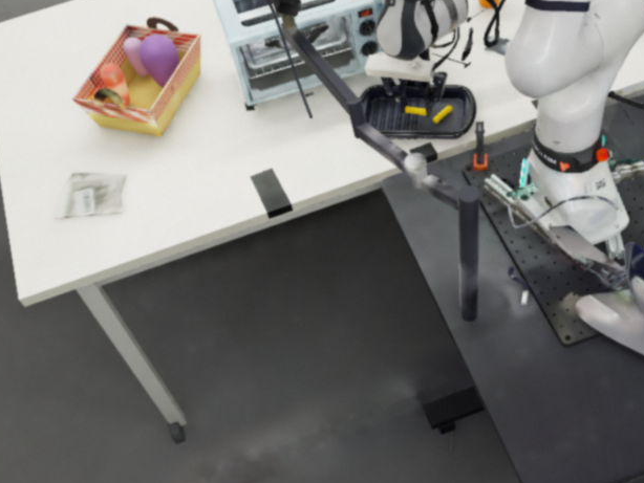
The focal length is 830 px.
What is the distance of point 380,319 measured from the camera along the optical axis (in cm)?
238.1

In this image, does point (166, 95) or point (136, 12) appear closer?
point (166, 95)

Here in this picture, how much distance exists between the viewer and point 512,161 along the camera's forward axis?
166.1 centimetres

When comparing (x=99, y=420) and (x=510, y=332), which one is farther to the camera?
(x=99, y=420)

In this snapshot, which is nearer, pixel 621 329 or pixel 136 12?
pixel 621 329

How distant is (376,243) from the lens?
8.364 ft

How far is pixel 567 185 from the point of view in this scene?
1.44 meters

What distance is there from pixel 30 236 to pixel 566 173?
107.9cm

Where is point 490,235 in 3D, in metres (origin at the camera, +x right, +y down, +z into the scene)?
(0.321, -0.012, 1.571)

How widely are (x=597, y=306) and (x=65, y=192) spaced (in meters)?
1.12

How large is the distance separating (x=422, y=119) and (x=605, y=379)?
0.71 metres

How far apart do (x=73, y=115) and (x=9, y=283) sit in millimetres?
909

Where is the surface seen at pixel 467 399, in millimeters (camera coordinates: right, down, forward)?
(373, 406, 2094)

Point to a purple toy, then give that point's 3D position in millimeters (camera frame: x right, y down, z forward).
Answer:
[159, 55], at (-352, -406, 1874)

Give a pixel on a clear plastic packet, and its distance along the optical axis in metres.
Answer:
[70,199], 1.798 metres

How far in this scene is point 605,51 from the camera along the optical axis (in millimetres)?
1265

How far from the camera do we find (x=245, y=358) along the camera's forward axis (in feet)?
7.76

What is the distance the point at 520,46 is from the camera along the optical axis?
4.083 ft

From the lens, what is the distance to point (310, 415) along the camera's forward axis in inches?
87.62
